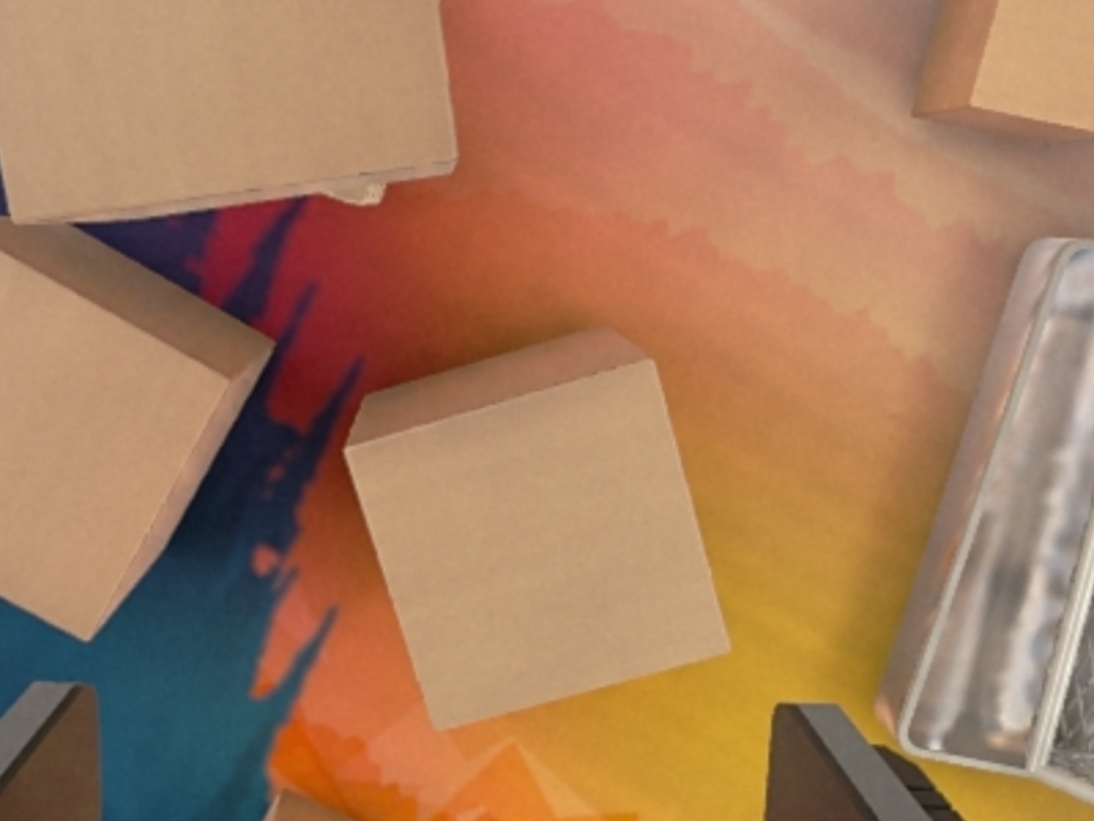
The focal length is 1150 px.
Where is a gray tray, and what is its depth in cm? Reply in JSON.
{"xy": [1040, 452], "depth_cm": 25.6}
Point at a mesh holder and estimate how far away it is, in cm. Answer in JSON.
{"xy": [1081, 592], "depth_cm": 24.8}
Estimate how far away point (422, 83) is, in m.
0.147
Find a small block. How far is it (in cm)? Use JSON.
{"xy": [1029, 42], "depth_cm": 22.6}
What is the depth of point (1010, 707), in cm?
26.8
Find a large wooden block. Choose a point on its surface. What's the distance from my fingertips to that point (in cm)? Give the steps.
Where the fingertips would meet: pixel (432, 742), depth ~ 15.2 cm
Large wooden block: pixel (504, 545), depth ~ 21.7 cm
Forward = object depth - fingertip depth = 21.7 - 15.2 = 6.5 cm
Right of the fingertips ~ 1.4 cm
Down from the fingertips ~ -2.0 cm
Total distance = sqrt(forward**2 + right**2 + down**2) = sqrt(6.5**2 + 1.4**2 + (-2.0)**2) = 6.9 cm
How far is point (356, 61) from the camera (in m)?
0.147
